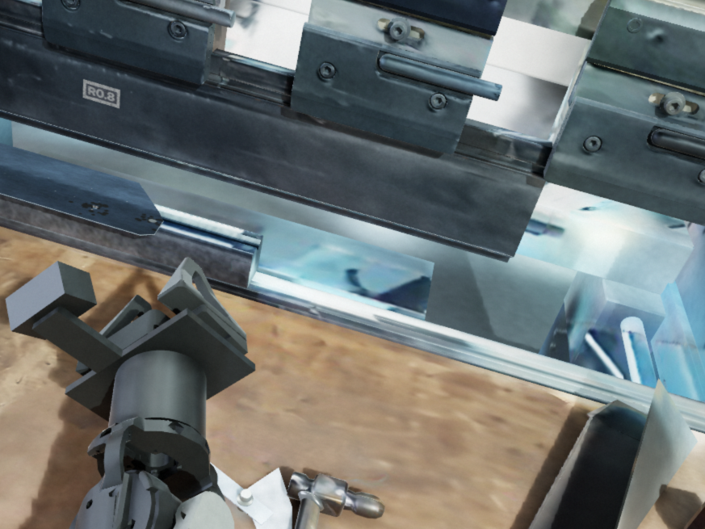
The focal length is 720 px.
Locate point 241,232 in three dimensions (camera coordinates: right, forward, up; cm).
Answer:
(-11.2, 72.8, 3.2)

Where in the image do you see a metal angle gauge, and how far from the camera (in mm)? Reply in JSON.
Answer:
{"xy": [267, 495], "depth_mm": 532}

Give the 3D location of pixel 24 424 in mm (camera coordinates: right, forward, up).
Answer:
(-247, 540, -121)

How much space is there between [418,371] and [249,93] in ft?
0.97

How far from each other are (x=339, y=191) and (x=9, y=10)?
32.6 centimetres

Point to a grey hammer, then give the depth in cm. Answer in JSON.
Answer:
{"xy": [332, 504], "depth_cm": 52.2}

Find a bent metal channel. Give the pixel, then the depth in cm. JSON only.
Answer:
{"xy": [589, 502], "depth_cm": 58.6}

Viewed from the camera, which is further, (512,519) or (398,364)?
(398,364)

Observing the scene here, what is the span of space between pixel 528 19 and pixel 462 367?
1.054 ft

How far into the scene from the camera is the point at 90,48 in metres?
0.61

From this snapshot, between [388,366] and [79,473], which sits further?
[388,366]

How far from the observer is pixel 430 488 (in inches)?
22.65

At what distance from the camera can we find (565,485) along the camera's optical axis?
58.9 cm

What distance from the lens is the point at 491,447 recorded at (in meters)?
0.63

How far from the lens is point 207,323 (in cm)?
46.5

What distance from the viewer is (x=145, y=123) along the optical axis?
66.4 cm

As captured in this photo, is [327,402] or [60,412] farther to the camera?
[327,402]

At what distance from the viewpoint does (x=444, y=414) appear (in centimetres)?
64.6

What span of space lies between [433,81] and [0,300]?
1.384 ft

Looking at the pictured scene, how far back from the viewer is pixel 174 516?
13.88 inches
